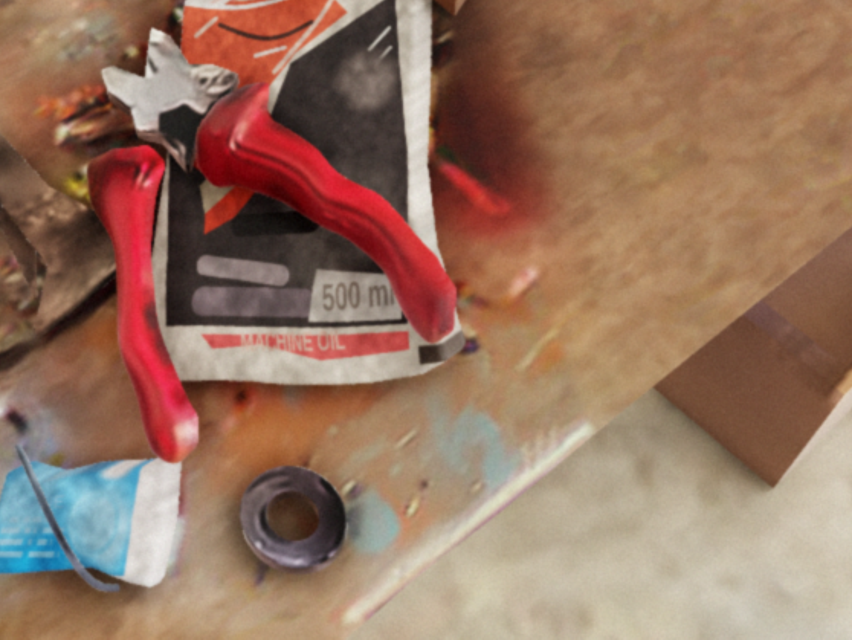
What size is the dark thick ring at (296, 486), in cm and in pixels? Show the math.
Actual size ≈ 3.7 cm
Opposite edges: (293, 465), (293, 574)
Apparent size = 574 - 465 = 109 px
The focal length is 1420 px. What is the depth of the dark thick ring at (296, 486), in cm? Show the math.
Distance = focal length * actual size / apparent size = 1420 * 3.7 / 109 = 48.2 cm
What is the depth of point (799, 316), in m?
1.05
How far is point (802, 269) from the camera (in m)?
1.07
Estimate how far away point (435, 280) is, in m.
0.49
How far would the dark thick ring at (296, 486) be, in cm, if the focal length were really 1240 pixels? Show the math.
Distance = focal length * actual size / apparent size = 1240 * 3.7 / 109 = 42.1 cm
